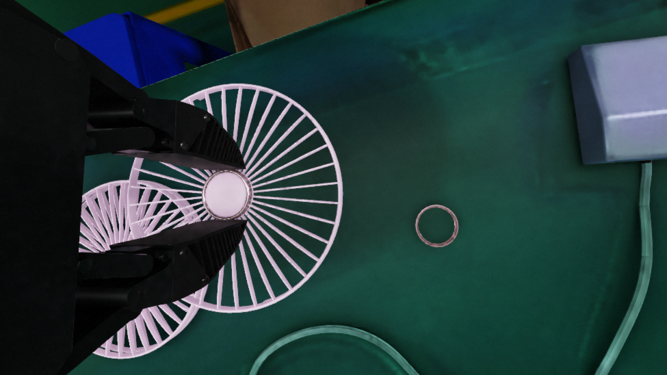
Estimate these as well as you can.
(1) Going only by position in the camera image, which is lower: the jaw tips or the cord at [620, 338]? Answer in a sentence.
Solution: In the camera image, the cord at [620, 338] appears lower than the jaw tips.
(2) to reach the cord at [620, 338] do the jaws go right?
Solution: Yes
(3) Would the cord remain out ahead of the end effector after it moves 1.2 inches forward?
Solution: Yes
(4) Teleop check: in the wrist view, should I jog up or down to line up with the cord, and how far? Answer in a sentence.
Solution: It's 3.7 inches down.
